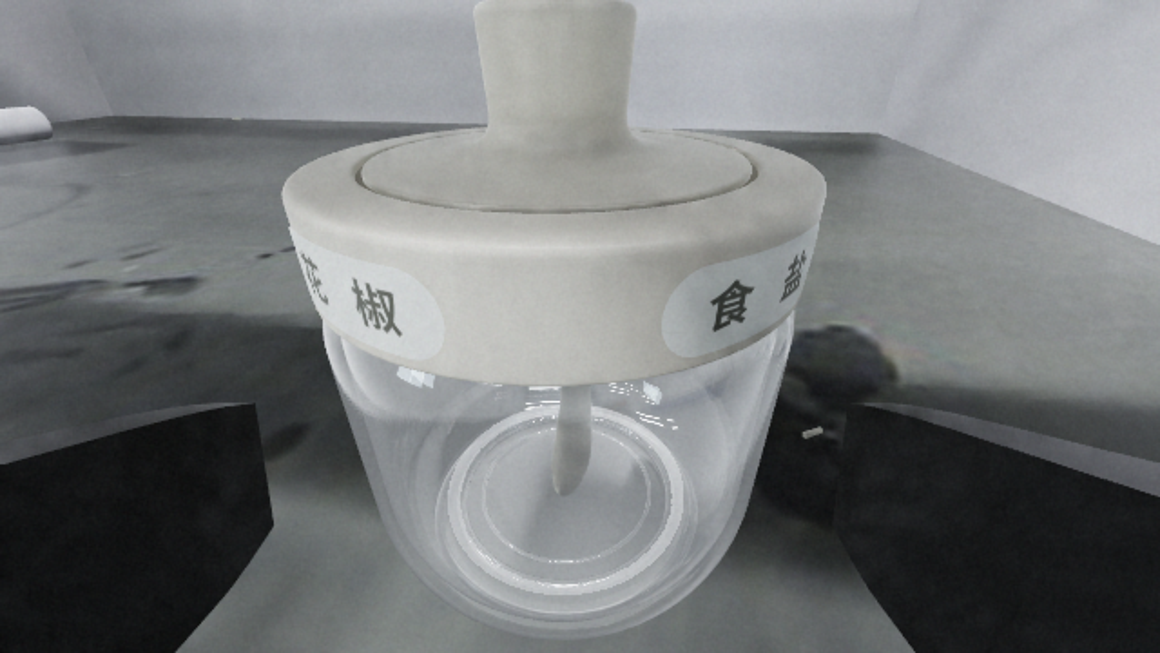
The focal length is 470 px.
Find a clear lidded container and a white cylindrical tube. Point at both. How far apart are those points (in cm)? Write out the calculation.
Clear lidded container: at (570, 410), depth ≈ 5.1 cm
White cylindrical tube: at (37, 126), depth ≈ 56.0 cm
Gap across the image ≈ 69.5 cm
Depth gap = 56.0 - 5.1 = 50.9 cm
Distance = √(gap across the image² + depth gap²) = √(69.5² + 50.9²) = 86.1 cm
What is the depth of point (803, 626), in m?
0.091
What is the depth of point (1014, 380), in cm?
15.8
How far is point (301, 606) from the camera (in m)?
0.094
